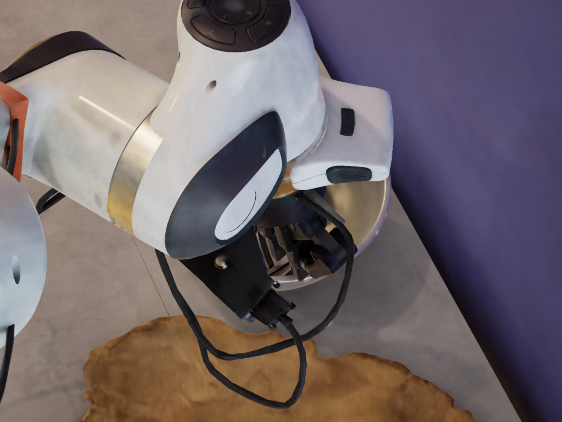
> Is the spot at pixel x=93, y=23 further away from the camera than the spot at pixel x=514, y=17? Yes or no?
Yes
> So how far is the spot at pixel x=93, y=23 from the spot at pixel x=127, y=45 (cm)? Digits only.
4
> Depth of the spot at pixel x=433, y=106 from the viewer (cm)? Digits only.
165
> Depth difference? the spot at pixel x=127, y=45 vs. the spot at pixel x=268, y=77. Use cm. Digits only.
54
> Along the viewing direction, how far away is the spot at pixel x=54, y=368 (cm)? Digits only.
163
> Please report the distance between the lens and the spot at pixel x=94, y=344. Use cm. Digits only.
164
